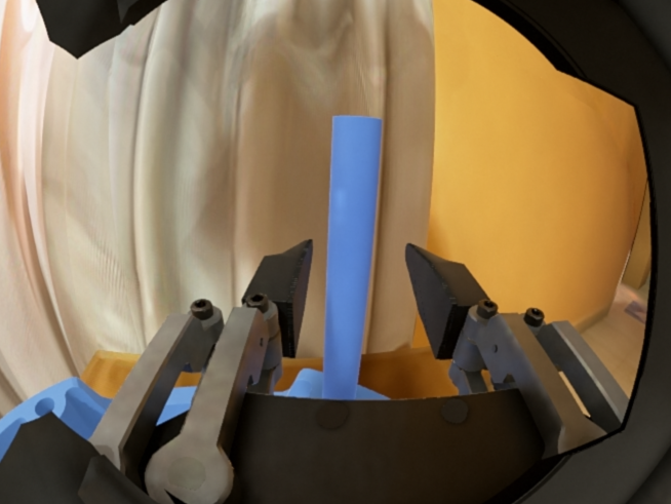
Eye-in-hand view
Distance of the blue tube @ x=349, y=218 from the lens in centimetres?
12.5cm
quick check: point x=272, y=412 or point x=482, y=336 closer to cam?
point x=272, y=412
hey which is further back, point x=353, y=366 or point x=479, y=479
point x=353, y=366
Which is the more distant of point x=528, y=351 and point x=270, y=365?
point x=270, y=365
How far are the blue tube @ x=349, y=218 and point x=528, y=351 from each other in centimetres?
9.1cm
